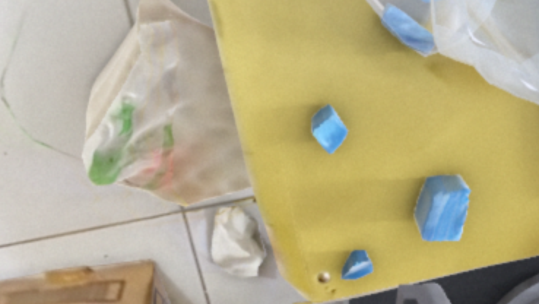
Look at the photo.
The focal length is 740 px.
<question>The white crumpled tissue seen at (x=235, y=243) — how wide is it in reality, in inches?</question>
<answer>2.3 in.</answer>
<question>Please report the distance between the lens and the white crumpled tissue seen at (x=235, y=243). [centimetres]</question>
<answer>80.2 cm.</answer>
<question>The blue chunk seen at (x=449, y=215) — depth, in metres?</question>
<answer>0.490 m.</answer>
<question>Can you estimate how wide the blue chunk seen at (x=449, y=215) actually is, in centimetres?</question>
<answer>3.6 cm.</answer>
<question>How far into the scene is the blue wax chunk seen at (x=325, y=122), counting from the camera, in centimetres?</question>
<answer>46.8 cm.</answer>
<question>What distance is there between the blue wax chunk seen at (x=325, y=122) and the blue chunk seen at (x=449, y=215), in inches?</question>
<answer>4.2 in.</answer>
